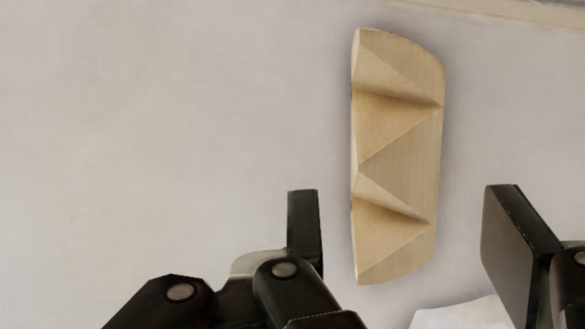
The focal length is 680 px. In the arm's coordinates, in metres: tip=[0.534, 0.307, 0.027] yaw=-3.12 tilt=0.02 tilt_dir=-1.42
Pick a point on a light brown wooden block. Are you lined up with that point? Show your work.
Light brown wooden block: pixel (406, 199)
Spot straight below the gripper: (389, 189)
Error right in the image ~ 0.005 m
Error up in the image ~ -0.003 m
Image right, in the arm's axes = (cos(yaw), sin(yaw)) = (cos(-3.12), sin(-3.12)) = (-1.000, -0.022)
Image up, in the arm's axes = (-sin(yaw), cos(yaw)) = (0.022, -1.000)
Move = error right * image right + error up * image up = 0.005 * (-1.000, -0.022) + (-0.003) * (0.022, -1.000) = (-0.005, 0.003) m
Target = tip + move = (0.534, 0.307) + (-0.005, 0.003) = (0.529, 0.310) m
Length of the move = sqrt((-0.005)**2 + 0.003**2) = 0.006 m
Lined up (within 0.02 m)? 0.006 < 0.02, so yes
